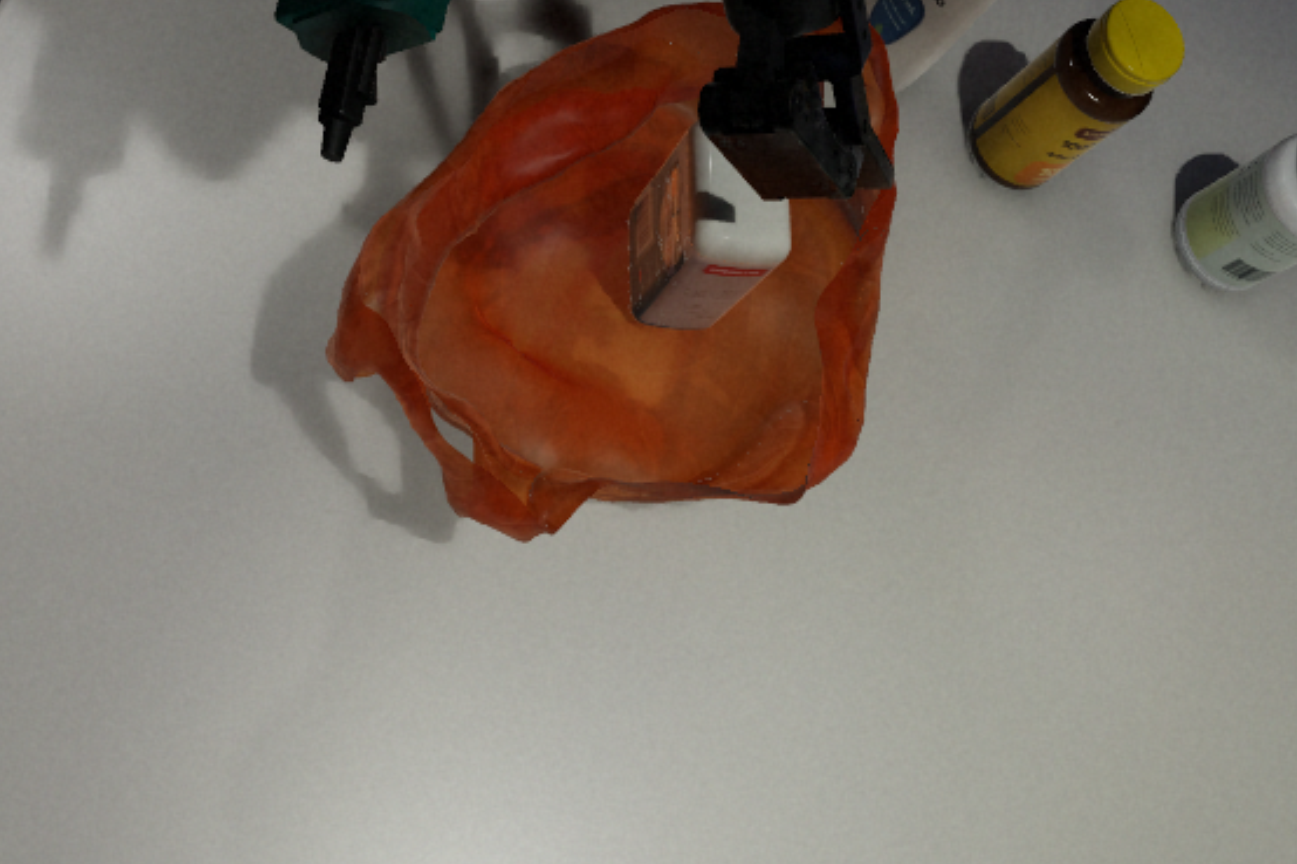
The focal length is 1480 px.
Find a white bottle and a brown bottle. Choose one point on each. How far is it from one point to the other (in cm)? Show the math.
White bottle: at (1274, 211), depth ≈ 69.4 cm
Brown bottle: at (1000, 129), depth ≈ 70.4 cm
Gap across the image ≈ 13.2 cm
Depth gap = 70.4 - 69.4 = 1.0 cm
Distance = √(gap across the image² + depth gap²) = √(13.2² + 1.0²) = 13.2 cm
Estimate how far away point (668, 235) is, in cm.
59.8
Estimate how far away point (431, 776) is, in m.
0.581
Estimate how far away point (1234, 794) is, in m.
0.693
